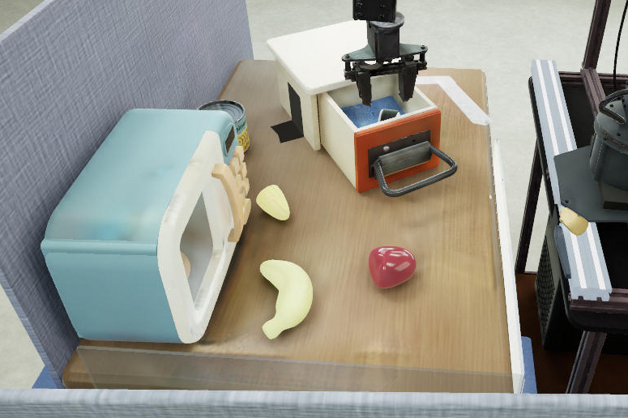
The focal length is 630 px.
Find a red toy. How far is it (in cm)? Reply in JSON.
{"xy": [398, 268], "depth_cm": 63.2}
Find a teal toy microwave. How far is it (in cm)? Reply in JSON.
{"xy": [163, 232], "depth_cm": 50.6}
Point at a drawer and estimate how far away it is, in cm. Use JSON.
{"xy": [395, 149], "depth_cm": 75.6}
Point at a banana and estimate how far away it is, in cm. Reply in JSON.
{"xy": [297, 302], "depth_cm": 60.1}
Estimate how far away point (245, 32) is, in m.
1.082
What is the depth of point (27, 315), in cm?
52.4
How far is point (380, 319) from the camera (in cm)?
62.0
